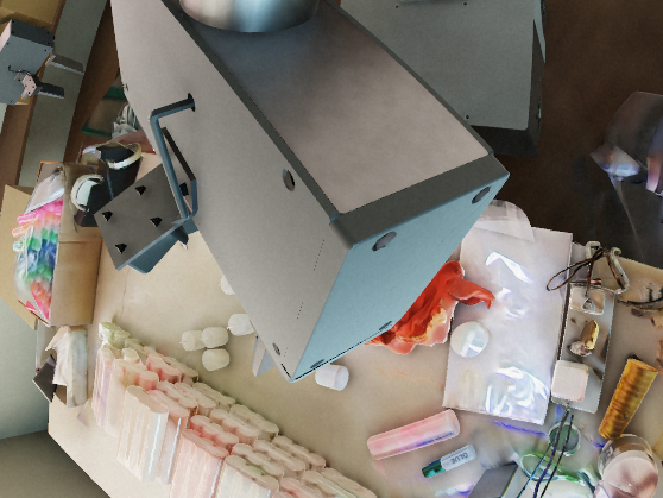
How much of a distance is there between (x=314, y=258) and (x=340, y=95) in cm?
3.5

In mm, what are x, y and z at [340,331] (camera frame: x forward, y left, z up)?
(120, -2, -21)

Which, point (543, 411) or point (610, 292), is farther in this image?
point (543, 411)

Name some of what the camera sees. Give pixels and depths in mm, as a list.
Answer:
- golden thread spool (617, 415): 482 mm
- adapter box (493, 490): 491 mm
- white candle (333, 372): 683 mm

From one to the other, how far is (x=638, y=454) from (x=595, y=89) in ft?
3.654

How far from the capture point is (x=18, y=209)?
1.483 meters

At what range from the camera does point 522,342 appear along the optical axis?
572 millimetres

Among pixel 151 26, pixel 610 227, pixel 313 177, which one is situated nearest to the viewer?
pixel 313 177

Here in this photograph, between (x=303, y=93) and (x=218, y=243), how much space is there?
70 mm

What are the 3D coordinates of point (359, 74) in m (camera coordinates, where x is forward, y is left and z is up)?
(0.102, -0.007, 0.040)

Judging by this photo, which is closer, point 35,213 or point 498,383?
point 498,383

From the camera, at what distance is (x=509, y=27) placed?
992 millimetres

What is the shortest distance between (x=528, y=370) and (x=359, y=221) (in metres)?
0.572

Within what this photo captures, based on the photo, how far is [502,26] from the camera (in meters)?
1.000

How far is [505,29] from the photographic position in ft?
3.268

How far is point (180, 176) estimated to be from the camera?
5.94 inches

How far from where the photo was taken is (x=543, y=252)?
56.4 cm

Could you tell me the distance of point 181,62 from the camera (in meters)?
0.112
